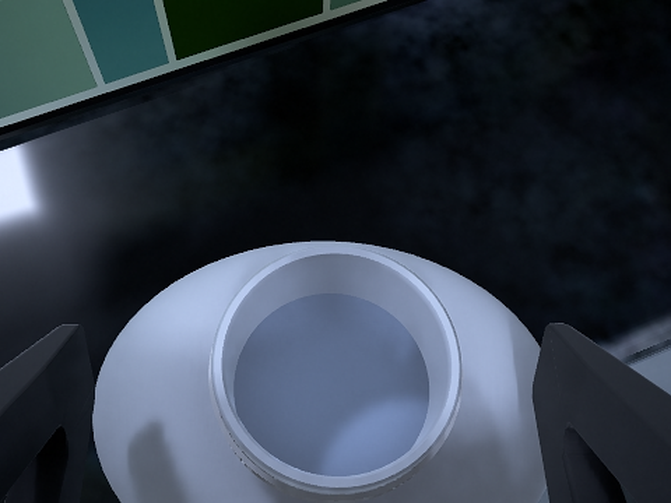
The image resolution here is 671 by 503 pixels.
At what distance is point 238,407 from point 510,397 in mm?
45

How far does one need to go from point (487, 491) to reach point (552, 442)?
1.9cm

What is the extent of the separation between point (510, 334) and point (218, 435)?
0.052 meters

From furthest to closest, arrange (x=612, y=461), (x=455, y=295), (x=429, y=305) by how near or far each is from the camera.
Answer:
(x=455, y=295)
(x=429, y=305)
(x=612, y=461)

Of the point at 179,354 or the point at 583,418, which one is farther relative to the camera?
the point at 179,354

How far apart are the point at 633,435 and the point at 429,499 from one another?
0.044m

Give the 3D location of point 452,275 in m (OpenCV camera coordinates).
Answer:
(0.020, 0.004, 0.145)

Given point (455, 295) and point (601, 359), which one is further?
point (455, 295)

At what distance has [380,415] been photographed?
0.458 feet

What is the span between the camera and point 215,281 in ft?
0.454

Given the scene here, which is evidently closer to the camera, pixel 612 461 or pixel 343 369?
pixel 612 461

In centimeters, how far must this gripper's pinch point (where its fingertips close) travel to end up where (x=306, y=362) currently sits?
2.2

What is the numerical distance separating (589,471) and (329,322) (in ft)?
0.172

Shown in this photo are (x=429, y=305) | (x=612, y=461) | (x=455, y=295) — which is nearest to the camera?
(x=612, y=461)

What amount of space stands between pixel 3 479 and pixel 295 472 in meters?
0.038

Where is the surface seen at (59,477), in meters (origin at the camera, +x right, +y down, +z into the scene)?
(-0.036, 0.030, 0.106)

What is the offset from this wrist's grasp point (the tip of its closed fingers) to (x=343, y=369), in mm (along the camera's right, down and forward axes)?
(5, 5, 21)

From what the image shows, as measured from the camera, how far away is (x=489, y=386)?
0.132 meters

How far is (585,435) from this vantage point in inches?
4.03

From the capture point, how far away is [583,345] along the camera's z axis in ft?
0.354

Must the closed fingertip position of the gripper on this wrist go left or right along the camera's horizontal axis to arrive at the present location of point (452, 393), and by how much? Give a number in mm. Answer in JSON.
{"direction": "right", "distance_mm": 19}

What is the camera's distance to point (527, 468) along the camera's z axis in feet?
0.438

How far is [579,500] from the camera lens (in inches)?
4.20

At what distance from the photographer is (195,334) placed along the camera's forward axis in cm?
13.2

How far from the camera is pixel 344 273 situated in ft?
0.414

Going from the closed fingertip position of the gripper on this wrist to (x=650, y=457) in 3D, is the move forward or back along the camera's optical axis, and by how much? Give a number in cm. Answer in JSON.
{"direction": "back", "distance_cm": 3.6}

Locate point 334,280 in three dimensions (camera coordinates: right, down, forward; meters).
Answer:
(0.000, 0.005, 0.129)
